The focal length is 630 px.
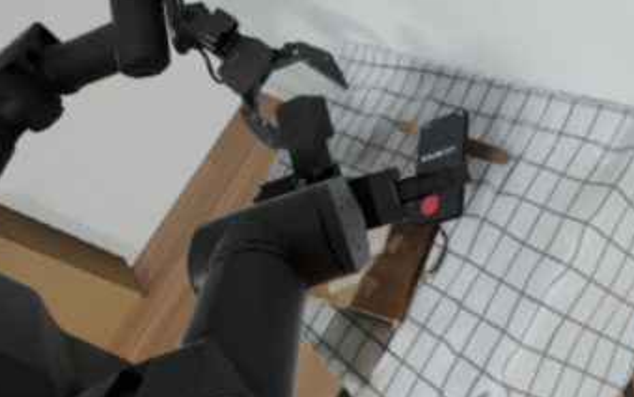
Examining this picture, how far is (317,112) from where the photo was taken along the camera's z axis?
0.620 meters

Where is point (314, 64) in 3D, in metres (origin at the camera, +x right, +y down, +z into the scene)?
(-0.004, -0.191, 0.886)

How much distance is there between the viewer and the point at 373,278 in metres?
0.851

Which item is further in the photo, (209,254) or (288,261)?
(209,254)

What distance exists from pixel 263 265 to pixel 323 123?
23.2cm

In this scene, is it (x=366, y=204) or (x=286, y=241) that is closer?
(x=286, y=241)

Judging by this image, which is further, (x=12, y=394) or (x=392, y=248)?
(x=392, y=248)

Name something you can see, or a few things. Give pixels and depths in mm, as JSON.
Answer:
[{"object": "wooden rolling pin", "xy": [482, 148], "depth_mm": 799}, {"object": "wooden board", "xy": [388, 276], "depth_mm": 832}]

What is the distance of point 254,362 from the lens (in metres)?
0.354

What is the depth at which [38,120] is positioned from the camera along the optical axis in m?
1.047

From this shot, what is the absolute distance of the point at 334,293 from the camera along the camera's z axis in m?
0.895

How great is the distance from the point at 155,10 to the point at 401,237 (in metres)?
0.486

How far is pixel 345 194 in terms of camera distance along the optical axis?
1.671 ft

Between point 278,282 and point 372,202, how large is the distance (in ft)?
0.736

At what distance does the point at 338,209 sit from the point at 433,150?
1.219 feet

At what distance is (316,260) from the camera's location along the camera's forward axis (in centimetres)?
46.1

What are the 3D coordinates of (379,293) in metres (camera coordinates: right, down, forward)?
(0.083, 0.125, 0.830)

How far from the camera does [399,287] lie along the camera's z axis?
2.651 ft
